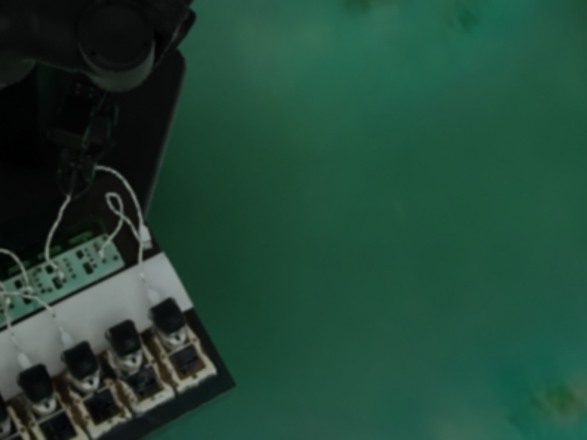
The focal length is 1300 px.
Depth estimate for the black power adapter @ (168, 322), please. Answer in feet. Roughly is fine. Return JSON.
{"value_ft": 6}
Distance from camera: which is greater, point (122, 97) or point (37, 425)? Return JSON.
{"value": "point (122, 97)"}
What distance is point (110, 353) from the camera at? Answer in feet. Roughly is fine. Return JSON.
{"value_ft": 6}
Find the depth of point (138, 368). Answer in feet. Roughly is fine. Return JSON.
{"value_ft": 6}
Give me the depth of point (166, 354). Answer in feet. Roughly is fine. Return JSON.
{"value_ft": 6}
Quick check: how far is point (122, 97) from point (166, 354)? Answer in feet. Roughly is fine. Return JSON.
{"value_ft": 3}
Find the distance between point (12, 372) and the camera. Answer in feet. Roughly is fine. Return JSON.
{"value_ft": 6}
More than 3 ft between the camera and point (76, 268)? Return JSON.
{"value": true}
